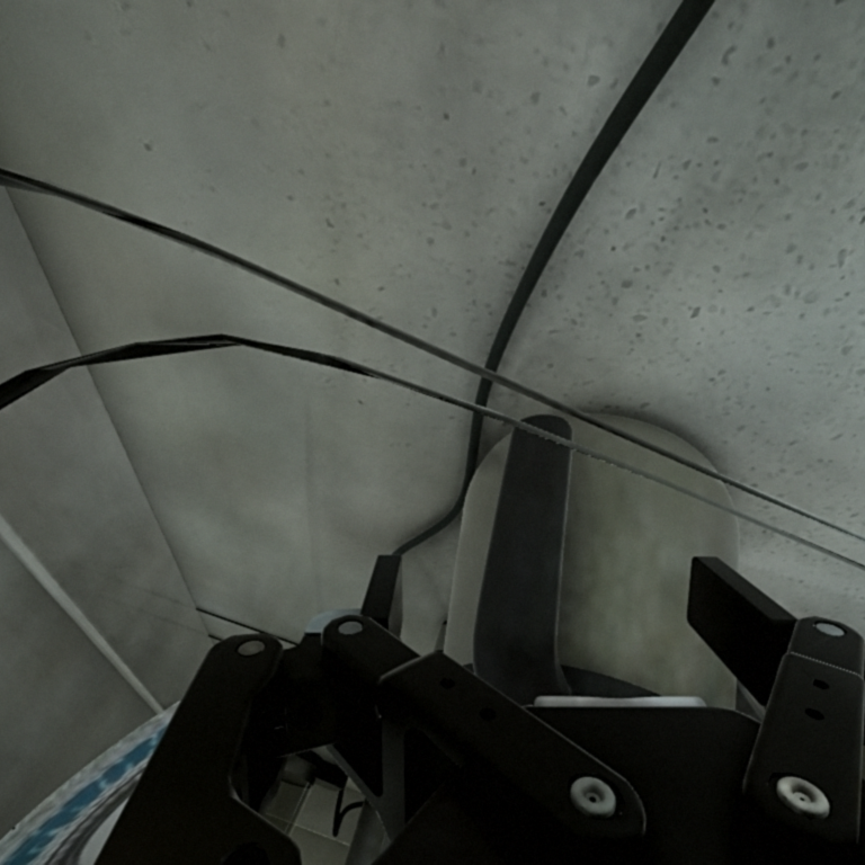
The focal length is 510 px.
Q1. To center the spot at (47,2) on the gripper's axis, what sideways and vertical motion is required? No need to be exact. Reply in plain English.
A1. The gripper should go 20 centimetres left and 21 centimetres up.

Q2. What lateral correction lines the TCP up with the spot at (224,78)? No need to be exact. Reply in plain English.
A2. Roughly 12 centimetres left for the spot at (224,78).

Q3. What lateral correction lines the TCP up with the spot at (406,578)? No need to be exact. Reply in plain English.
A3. Roughly 6 centimetres left for the spot at (406,578).

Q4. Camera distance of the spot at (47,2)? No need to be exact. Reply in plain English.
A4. That's 21 centimetres.

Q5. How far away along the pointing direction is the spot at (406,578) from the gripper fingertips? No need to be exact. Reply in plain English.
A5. Approximately 29 centimetres.

